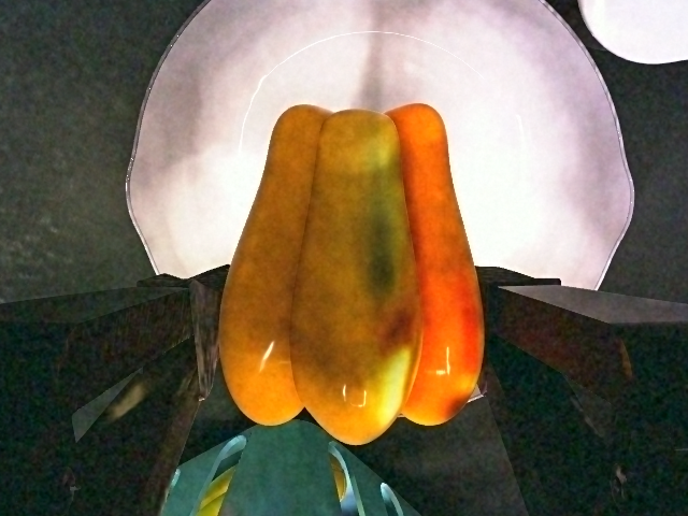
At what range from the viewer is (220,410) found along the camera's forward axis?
0.255m

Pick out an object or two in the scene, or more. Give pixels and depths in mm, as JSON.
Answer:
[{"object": "bell pepper", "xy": [352, 299], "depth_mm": 108}]

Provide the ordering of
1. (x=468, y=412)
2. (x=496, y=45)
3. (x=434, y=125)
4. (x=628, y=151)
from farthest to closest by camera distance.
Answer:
(x=468, y=412) → (x=628, y=151) → (x=496, y=45) → (x=434, y=125)

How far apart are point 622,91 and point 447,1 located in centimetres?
5.8

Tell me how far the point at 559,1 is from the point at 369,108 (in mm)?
54

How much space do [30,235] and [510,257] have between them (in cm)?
14.6

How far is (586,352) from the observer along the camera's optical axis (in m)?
0.088

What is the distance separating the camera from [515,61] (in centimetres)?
17.5

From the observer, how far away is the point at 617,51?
0.149m

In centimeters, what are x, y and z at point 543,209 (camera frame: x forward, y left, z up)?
(18.9, -5.5, 1.3)

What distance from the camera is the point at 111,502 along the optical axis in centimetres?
10.3

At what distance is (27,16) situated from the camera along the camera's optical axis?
177 millimetres

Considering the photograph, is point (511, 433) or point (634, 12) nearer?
point (511, 433)

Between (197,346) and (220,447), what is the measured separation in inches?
5.41

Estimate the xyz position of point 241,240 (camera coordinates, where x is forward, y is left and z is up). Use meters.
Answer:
(0.120, 0.018, 0.003)

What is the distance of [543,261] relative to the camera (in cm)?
18.9

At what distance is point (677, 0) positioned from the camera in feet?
0.469

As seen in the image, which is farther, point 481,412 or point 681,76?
point 481,412
